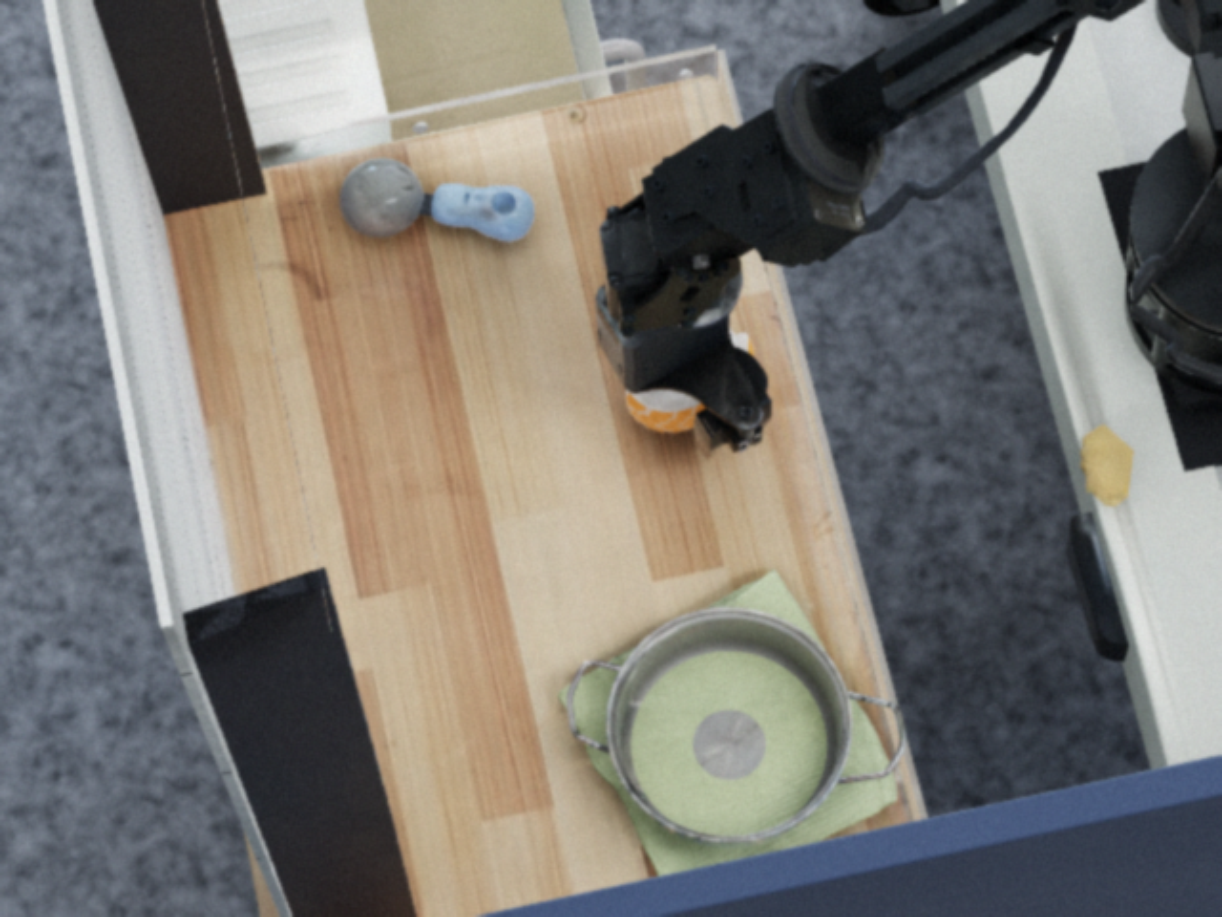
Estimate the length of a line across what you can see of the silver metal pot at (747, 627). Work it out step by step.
True span: about 9.7 cm
Edges: (622, 783), (833, 663)
Span in the image = sqrt((833 - 622)^2 + (783 - 663)^2) = 243 px
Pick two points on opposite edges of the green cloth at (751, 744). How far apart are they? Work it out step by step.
True span: about 7.9 cm
Edges: (630, 744), (826, 744)
Span in the image = 826 - 630 = 196 px
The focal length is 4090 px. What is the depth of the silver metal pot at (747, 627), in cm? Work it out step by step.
Depth = focal length * true span / span in the image = 4090 * 9.7 / 243 = 163.3 cm
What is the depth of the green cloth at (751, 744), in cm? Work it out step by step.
Depth = focal length * true span / span in the image = 4090 * 7.9 / 196 = 164.9 cm
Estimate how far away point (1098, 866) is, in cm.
138.8
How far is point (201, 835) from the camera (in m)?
2.20
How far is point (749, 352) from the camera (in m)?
1.69
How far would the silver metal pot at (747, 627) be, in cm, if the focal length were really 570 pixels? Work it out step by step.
Depth = focal length * true span / span in the image = 570 * 9.7 / 243 = 22.8 cm
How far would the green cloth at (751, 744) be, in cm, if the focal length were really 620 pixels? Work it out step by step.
Depth = focal length * true span / span in the image = 620 * 7.9 / 196 = 25.0 cm
